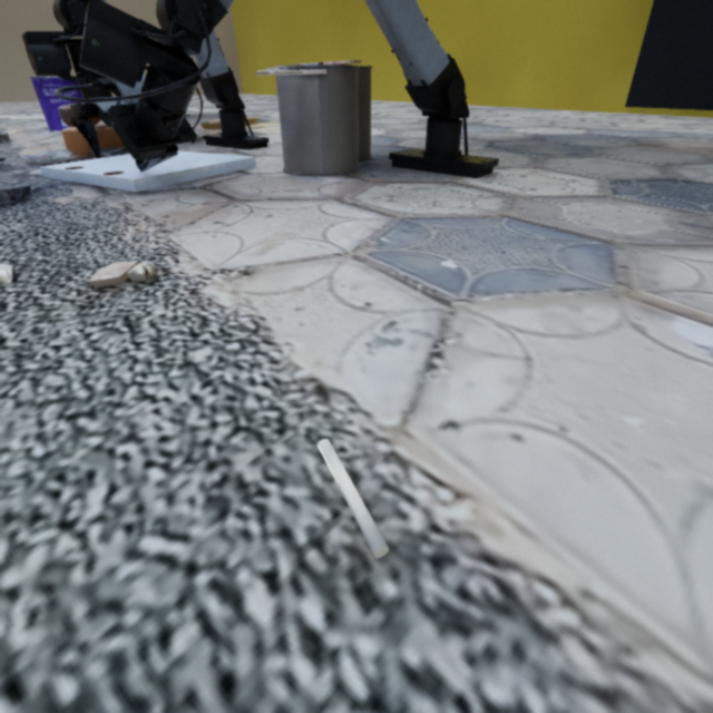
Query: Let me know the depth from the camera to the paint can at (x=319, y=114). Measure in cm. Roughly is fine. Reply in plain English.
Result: The camera is 71 cm from the paint can at (x=319, y=114).
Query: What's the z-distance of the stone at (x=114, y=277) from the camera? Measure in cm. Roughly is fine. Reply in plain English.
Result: 38 cm.
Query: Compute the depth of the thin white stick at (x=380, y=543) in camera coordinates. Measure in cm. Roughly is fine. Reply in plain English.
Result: It's 17 cm away.
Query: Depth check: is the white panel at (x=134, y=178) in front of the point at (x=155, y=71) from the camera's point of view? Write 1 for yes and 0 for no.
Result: 0
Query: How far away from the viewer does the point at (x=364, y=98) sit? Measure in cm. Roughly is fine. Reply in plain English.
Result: I'd estimate 86 cm.
